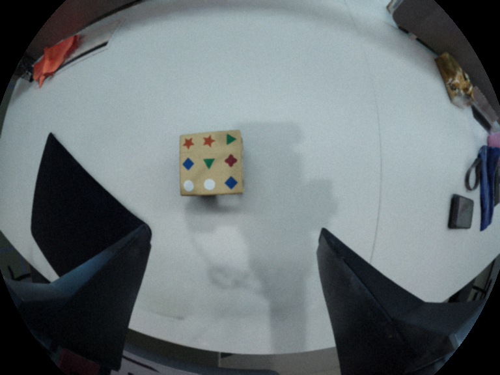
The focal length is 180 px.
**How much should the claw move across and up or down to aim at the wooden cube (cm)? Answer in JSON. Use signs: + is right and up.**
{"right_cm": -2.7, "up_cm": 0.4}

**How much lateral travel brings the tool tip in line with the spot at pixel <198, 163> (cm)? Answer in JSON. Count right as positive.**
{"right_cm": -3.5}

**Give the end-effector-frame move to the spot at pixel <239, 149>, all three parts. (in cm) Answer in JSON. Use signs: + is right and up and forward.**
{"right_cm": 0.1, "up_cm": 2.1, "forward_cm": 8.9}

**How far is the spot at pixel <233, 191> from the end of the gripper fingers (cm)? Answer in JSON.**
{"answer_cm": 7.3}

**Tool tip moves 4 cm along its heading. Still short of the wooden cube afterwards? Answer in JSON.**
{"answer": true}

